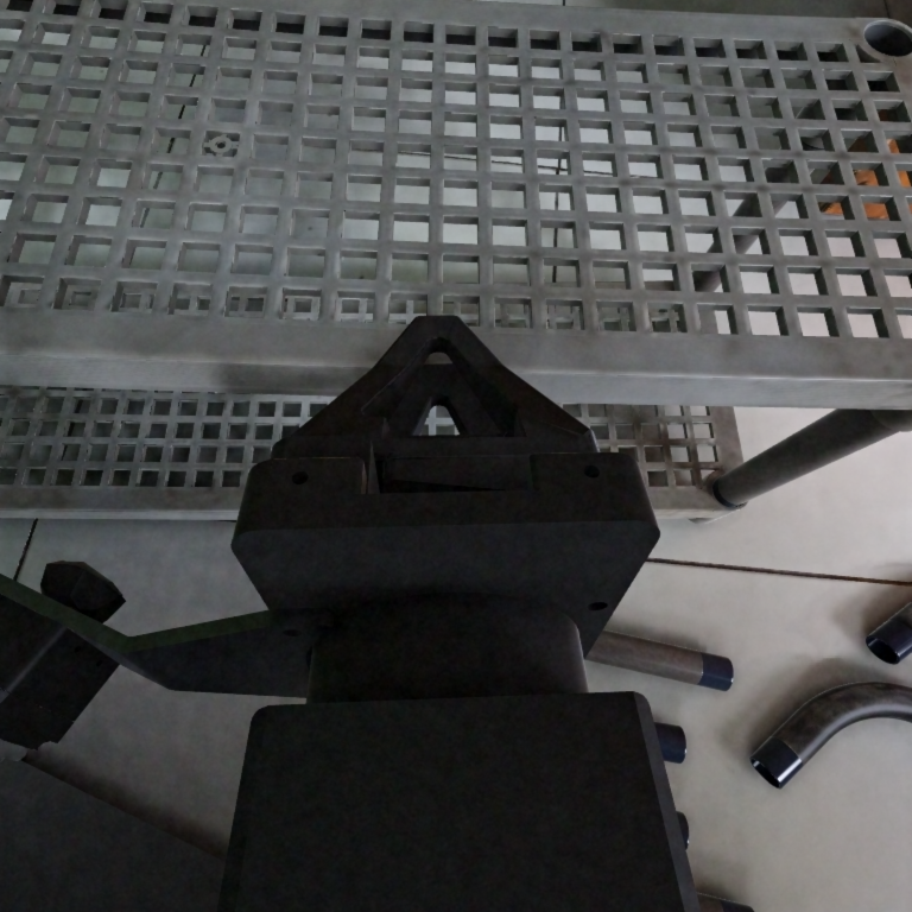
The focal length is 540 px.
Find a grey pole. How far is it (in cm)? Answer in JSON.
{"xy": [624, 657], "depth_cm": 38.4}
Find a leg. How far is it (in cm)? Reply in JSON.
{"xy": [824, 442], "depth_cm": 28.9}
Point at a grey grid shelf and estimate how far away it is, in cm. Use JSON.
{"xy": [71, 498], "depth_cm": 38.9}
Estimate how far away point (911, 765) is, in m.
0.389
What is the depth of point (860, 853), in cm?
37.0
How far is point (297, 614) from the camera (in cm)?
9.7
